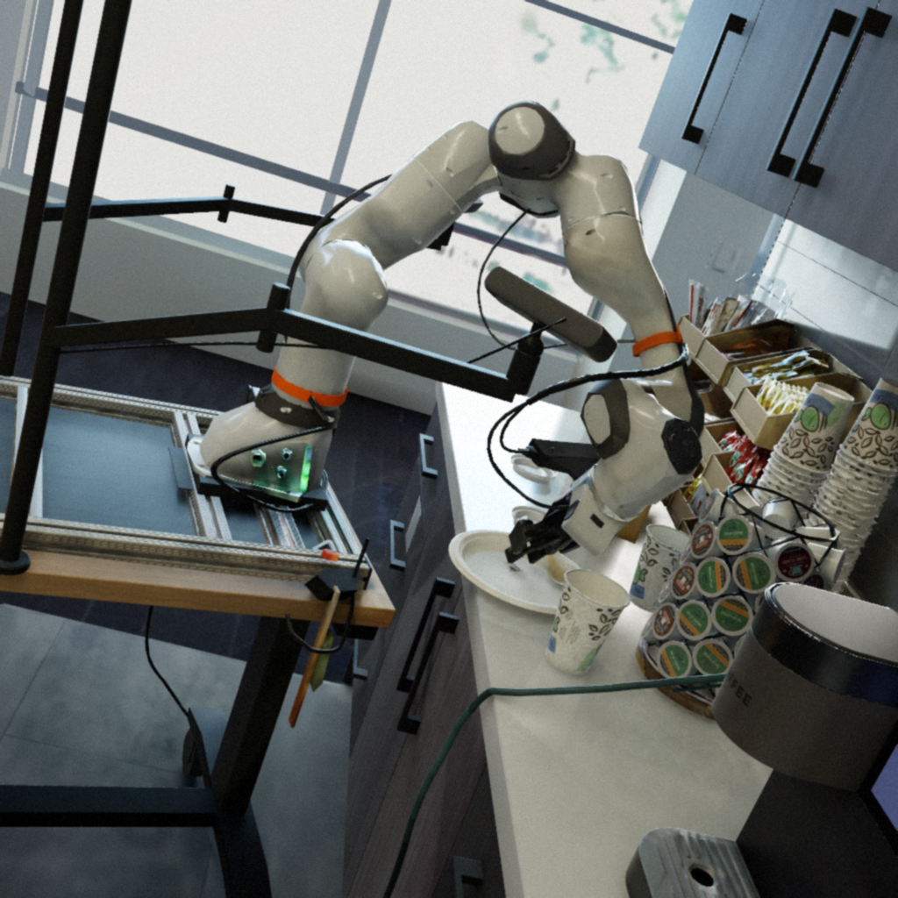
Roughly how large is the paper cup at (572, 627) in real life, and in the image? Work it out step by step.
Physical size ≈ 13.3 cm
Edge pixels: (550, 662), (605, 576)
Apparent size = √((605 - 550)² + (662 - 576)²) = 102 px
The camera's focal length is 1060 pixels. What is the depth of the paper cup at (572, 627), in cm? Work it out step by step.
Distance = focal length × physical size / apparent size = 1060 × 13.3 / 102 = 138.2 cm
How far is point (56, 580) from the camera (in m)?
1.30
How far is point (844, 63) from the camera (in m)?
1.30
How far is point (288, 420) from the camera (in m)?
1.59
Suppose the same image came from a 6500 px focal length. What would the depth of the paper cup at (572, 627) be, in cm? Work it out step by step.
Distance = focal length × physical size / apparent size = 6500 × 13.3 / 102 = 847.5 cm
